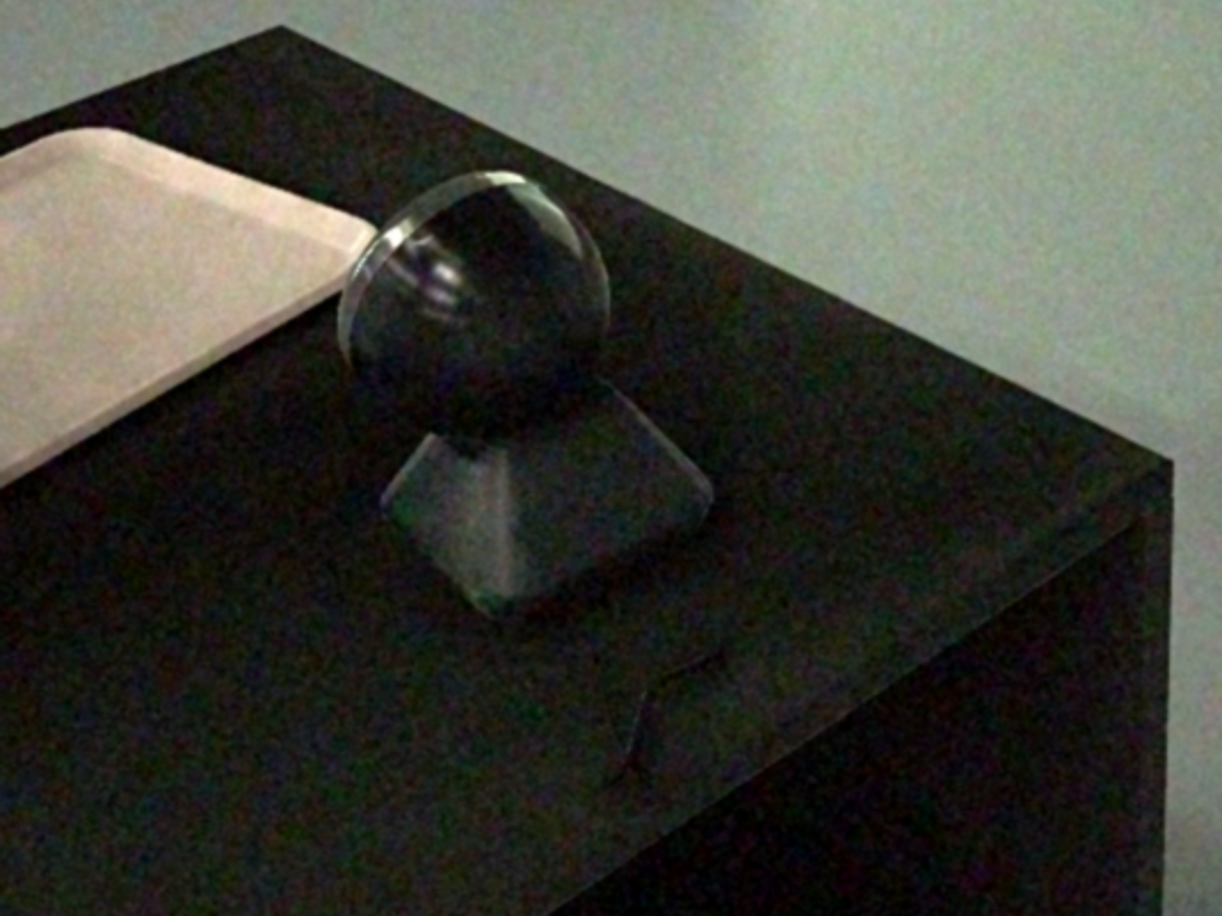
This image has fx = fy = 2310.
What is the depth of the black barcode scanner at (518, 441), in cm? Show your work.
True size ≈ 15.2 cm
Edge pixels: (405, 205), (590, 591)
Apparent size = √((590 − 405)² + (591 − 205)²) = 428 px
Distance from the camera = focal length × true size / apparent size = 2310 × 15.2 / 428 = 82.0 cm
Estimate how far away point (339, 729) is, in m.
0.78
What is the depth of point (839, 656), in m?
0.79
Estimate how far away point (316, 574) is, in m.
0.85
